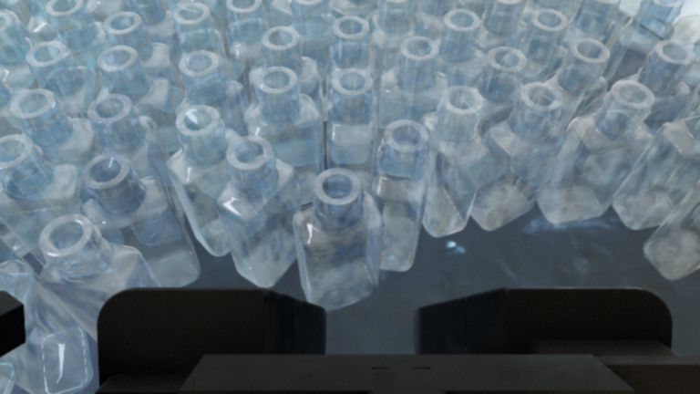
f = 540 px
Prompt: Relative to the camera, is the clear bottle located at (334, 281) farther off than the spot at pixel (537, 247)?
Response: No.

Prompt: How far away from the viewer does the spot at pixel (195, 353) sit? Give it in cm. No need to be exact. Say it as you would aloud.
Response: Nine centimetres.

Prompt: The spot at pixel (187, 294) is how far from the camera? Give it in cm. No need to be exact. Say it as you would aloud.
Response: Nine centimetres.

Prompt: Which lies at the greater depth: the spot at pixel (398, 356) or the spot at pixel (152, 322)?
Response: The spot at pixel (152, 322).

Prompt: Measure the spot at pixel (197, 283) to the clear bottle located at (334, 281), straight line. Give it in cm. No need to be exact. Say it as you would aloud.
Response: Eight centimetres.

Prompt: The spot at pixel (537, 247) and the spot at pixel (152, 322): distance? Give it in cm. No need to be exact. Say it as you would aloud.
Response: Twenty-three centimetres.

